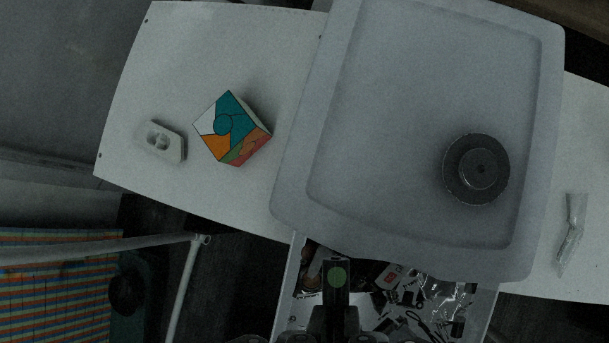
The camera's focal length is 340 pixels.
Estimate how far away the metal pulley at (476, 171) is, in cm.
20.0
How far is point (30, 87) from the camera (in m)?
0.708
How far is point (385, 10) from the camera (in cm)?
22.9
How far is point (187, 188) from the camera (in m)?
0.402
